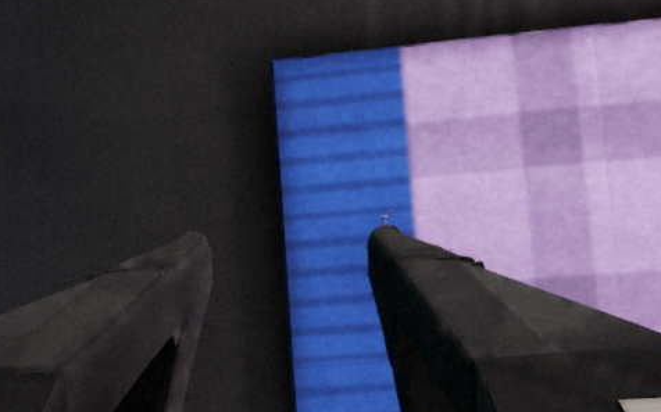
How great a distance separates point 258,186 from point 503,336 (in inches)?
5.27

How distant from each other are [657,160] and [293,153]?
0.087 metres

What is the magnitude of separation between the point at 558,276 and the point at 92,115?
0.421 ft

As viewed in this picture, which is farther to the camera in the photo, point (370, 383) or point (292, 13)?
point (292, 13)

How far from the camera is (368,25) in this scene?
0.747ft

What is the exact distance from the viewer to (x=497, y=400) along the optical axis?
0.088m

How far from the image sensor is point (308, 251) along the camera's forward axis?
21.4 centimetres

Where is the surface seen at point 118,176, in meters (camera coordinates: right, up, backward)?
(-0.057, 0.008, -0.232)

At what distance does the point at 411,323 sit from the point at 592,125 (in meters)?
0.099

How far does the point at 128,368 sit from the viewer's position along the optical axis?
0.117m

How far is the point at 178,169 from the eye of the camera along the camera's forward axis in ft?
0.755

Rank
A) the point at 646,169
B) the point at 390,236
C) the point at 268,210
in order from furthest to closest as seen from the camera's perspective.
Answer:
the point at 268,210
the point at 646,169
the point at 390,236

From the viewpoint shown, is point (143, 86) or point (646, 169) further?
point (143, 86)

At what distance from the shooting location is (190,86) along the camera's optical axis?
23.2cm

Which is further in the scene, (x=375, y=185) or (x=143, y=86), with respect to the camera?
(x=143, y=86)

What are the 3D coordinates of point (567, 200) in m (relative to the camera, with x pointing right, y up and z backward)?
(0.056, 0.001, -0.207)

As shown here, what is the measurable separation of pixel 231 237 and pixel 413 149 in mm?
53

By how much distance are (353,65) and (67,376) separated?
0.138m

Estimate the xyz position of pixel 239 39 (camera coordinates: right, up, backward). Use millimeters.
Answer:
(-24, 44, -232)

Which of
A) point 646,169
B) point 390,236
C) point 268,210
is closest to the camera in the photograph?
point 390,236

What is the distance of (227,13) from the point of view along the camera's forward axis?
233 mm

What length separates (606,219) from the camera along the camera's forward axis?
20.6cm

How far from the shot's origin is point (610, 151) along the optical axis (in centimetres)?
20.7
